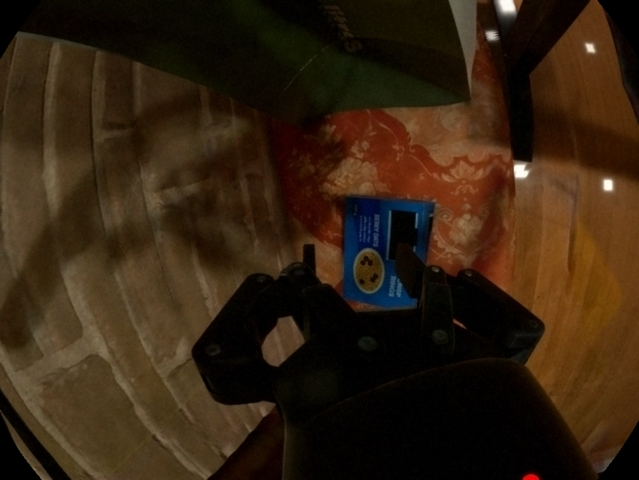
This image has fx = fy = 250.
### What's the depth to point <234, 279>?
39.5 cm

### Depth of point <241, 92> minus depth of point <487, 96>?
-5.9 cm

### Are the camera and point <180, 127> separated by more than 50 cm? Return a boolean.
false

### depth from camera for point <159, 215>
28.3 cm

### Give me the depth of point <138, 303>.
24.8 cm

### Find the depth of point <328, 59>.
28.8 cm

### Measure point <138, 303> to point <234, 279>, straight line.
16.9 cm

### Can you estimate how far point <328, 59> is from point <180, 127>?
23.1 cm

